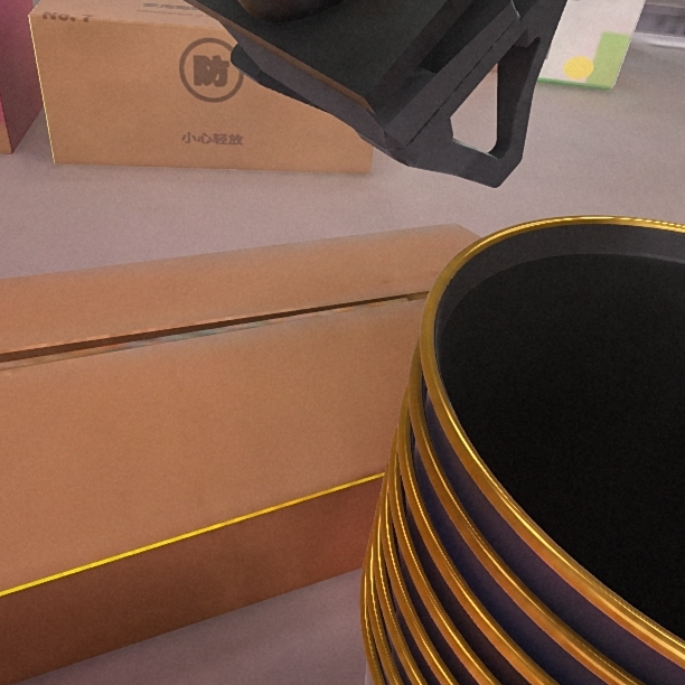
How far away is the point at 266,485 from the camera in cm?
50.1

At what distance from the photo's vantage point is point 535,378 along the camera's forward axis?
0.371 metres

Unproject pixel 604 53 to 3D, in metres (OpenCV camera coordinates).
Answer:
(0.795, -0.877, 1.916)

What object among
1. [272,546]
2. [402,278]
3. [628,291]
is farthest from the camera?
[402,278]

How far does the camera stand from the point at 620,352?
365 mm

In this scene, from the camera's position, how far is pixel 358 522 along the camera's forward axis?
59.1cm

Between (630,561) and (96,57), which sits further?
(96,57)

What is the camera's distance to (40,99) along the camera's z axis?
1.403 metres

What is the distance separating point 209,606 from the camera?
1.906ft

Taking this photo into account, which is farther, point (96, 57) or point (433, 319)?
point (96, 57)

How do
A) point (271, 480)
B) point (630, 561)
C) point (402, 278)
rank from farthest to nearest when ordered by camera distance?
point (402, 278) → point (271, 480) → point (630, 561)

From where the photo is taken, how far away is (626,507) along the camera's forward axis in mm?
416

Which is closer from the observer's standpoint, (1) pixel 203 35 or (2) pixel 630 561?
(2) pixel 630 561

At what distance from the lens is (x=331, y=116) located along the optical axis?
125.1 centimetres

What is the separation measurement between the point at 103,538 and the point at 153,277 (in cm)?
31.6

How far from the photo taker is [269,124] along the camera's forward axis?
1.242 metres

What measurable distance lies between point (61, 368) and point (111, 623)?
0.702 ft

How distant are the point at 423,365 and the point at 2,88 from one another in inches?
49.35

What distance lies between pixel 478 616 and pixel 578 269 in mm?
194

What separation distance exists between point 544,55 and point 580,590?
0.148 meters

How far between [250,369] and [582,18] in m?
1.799

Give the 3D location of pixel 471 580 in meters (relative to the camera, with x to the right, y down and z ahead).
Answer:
(0.044, 0.080, 0.220)

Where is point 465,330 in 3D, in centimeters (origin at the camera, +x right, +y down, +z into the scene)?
(5.8, -0.6, 30.5)
